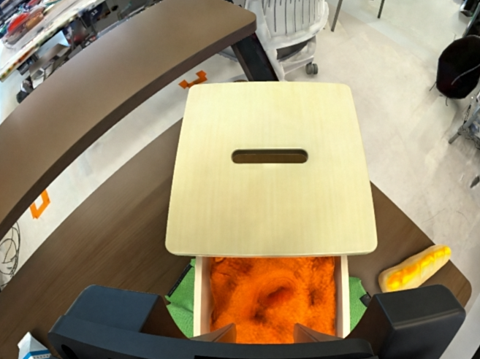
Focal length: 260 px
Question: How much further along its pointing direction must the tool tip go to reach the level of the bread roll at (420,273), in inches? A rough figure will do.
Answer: 3

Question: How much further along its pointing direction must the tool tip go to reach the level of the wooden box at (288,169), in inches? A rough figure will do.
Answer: 3

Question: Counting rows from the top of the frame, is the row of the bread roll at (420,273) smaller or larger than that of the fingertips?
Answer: smaller

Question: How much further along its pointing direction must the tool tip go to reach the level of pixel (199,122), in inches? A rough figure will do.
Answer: 4

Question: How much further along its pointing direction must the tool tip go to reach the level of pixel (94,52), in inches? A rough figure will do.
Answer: 7

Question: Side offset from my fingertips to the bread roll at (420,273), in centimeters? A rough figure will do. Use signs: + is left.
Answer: -17

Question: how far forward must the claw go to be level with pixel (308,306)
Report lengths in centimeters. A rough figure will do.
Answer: 4

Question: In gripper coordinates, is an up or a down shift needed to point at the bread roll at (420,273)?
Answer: down

